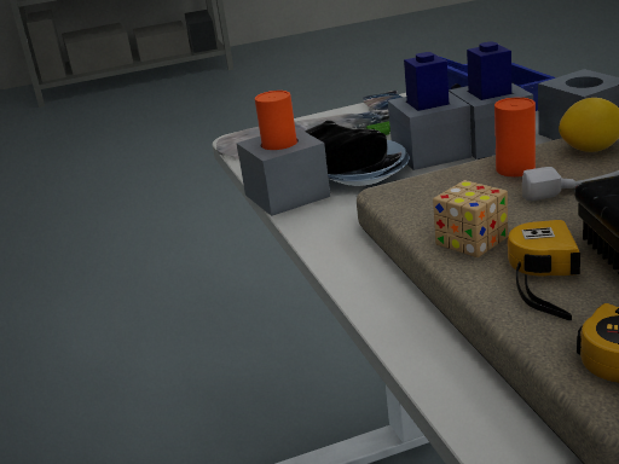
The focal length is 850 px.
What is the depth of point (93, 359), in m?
2.20
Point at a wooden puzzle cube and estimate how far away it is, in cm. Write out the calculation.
Location: (476, 218)
Edges: (434, 218), (507, 218)
Apparent size = 507 − 434 = 73 px
True size ≈ 7.7 cm
Distance = focal length × true size / apparent size = 850 × 7.7 / 73 = 89.7 cm
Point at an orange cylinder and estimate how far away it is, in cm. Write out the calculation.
Location: (522, 126)
Edges: (515, 98), (515, 176)
Apparent size = 176 − 98 = 78 px
True size ≈ 9.6 cm
Distance = focal length × true size / apparent size = 850 × 9.6 / 78 = 104.6 cm
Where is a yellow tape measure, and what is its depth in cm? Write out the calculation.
Location: (555, 245)
Edges: (516, 270), (580, 270)
Apparent size = 580 − 516 = 64 px
True size ≈ 6.0 cm
Distance = focal length × true size / apparent size = 850 × 6.0 / 64 = 79.7 cm
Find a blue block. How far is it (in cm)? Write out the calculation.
Location: (495, 65)
Edges: (488, 42), (490, 98)
Apparent size = √((490 − 488)² + (98 − 42)²) = 56 px
True size ≈ 8.0 cm
Distance = focal length × true size / apparent size = 850 × 8.0 / 56 = 121.4 cm
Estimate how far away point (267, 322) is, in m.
2.26
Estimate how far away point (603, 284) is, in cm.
81.0
